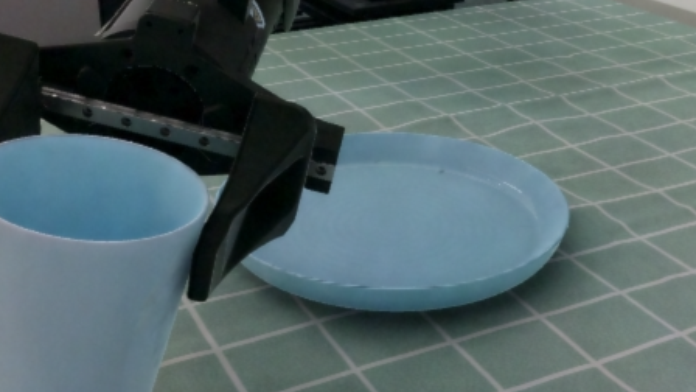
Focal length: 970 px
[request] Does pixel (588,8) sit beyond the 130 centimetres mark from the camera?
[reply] No
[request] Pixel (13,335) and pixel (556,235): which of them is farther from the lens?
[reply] Pixel (556,235) is farther.
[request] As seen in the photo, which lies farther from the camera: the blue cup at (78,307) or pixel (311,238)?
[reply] Pixel (311,238) is the farther one.
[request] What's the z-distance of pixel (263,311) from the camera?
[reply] I'd say 44.3 centimetres.
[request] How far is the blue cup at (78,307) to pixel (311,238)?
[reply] My estimate is 22.8 centimetres.
